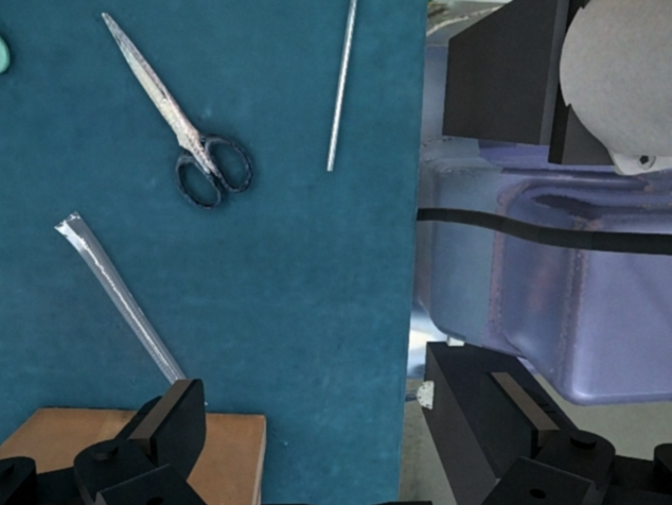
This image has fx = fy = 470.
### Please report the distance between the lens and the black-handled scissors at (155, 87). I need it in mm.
Approximately 384 mm

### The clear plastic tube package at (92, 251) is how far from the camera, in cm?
Approximately 41.3 cm

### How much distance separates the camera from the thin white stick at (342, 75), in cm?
Approximately 38.8 cm

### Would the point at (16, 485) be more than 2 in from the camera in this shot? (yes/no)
Yes

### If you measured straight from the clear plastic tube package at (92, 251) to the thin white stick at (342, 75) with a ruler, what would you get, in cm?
Approximately 26.7 cm

